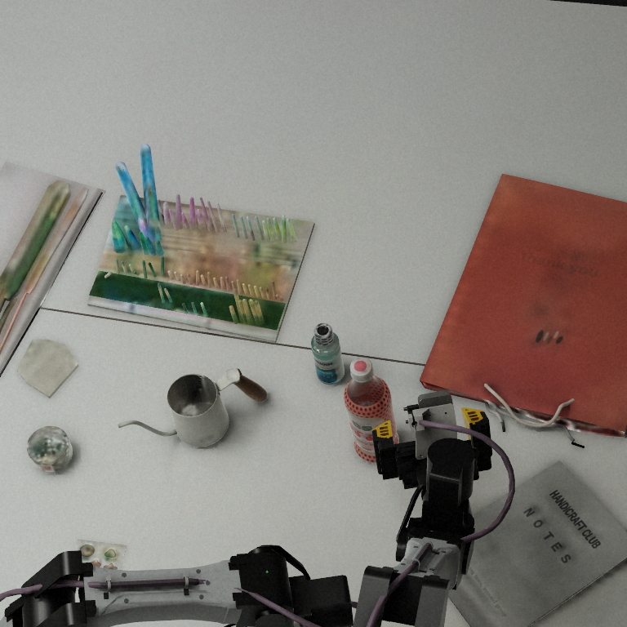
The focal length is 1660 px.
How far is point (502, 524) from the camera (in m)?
2.247
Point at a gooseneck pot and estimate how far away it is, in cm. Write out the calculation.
Location: (197, 424)
Edges: (172, 383), (217, 441)
Size in pixels = sqrt((217 - 172)^2 + (441 - 383)^2) = 73 px
Actual size ≈ 10.7 cm
Distance = focal length * actual size / size in pixels = 1660 * 10.7 / 73 = 243.3 cm
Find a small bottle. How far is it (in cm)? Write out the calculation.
Location: (326, 369)
Edges: (314, 361), (342, 356)
Size in pixels = sqrt((342 - 314)^2 + (361 - 356)^2) = 28 px
Actual size ≈ 4.0 cm
Distance = focal length * actual size / size in pixels = 1660 * 4.0 / 28 = 237.1 cm
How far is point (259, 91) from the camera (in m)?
2.726
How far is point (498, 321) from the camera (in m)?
2.416
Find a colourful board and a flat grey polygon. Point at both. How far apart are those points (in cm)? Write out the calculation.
Colourful board: at (227, 288), depth ≈ 250.2 cm
Flat grey polygon: at (38, 372), depth ≈ 246.3 cm
Difference in the image plane ≈ 30.5 cm
Depth difference = 250.2 - 246.3 = 3.9 cm
Straight-line distance = sqrt(difference in the image plane^2 + depth difference^2) = sqrt(30.5^2 + 3.9^2) = 30.7 cm
